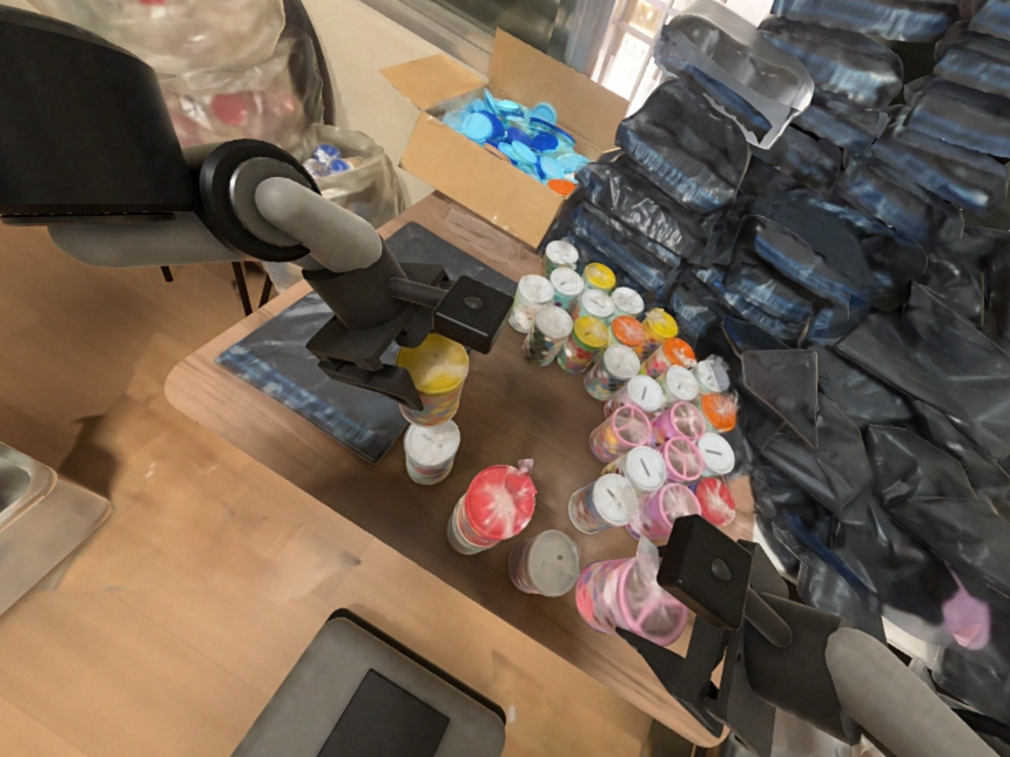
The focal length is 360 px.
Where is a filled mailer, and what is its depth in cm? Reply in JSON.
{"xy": [709, 147], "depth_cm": 53.3}
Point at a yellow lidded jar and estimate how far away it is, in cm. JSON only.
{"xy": [435, 413], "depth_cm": 35.3}
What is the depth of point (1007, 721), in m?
0.56
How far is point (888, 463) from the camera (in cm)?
55.8
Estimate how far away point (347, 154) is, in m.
1.04
